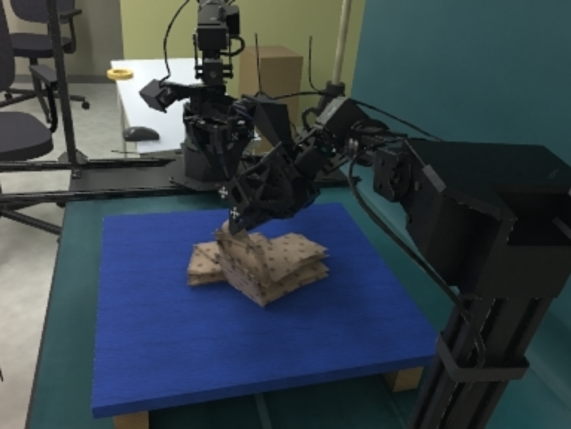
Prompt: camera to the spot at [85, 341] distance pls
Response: 765 millimetres.

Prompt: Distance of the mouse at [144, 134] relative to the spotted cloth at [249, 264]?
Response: 902 millimetres.

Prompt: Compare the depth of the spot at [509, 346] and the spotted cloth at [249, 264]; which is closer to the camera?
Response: The spot at [509, 346].

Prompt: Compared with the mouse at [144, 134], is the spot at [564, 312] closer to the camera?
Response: Yes.

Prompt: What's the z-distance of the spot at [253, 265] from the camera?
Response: 699 millimetres.

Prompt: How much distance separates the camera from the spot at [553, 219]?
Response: 253 millimetres.

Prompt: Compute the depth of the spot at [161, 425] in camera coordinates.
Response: 652 millimetres.

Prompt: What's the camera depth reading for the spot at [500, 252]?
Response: 231 millimetres.

